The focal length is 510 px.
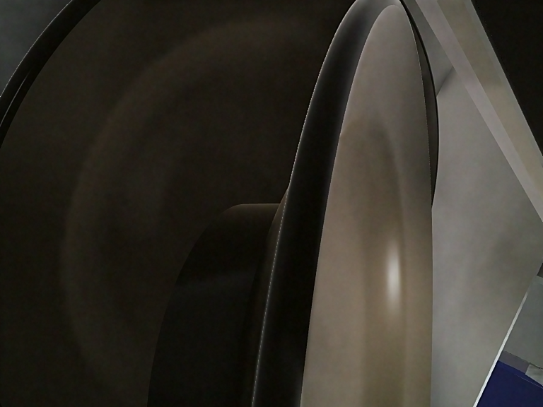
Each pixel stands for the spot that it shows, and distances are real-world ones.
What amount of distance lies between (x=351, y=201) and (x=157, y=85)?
0.081 meters

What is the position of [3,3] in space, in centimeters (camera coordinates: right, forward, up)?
(-8.8, 16.7, 6.6)

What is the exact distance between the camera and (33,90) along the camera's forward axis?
12.9 cm

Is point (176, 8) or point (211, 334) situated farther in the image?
point (176, 8)

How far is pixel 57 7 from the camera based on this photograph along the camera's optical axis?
178mm

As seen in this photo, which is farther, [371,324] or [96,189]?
[371,324]

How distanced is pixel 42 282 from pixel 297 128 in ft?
0.416

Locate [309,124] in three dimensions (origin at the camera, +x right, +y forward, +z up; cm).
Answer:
(0.5, 7.1, 1.1)

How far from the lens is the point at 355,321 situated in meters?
0.211

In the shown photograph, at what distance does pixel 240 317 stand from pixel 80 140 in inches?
2.84

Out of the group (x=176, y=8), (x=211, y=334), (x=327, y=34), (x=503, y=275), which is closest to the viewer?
(x=211, y=334)

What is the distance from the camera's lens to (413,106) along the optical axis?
19.6cm

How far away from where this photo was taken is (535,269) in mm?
273

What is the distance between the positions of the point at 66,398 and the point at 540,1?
18.0cm

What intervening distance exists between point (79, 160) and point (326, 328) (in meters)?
0.097

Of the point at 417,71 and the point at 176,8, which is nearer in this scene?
the point at 176,8

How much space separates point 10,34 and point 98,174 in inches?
2.23

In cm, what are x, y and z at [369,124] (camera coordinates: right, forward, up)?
(3.1, 16.2, 2.5)

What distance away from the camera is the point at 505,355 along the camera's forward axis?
0.918 m

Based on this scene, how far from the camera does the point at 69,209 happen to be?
155 millimetres

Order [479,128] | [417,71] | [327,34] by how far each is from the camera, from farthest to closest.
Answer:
[479,128]
[327,34]
[417,71]

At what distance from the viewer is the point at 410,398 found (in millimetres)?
240

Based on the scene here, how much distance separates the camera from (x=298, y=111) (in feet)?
0.750
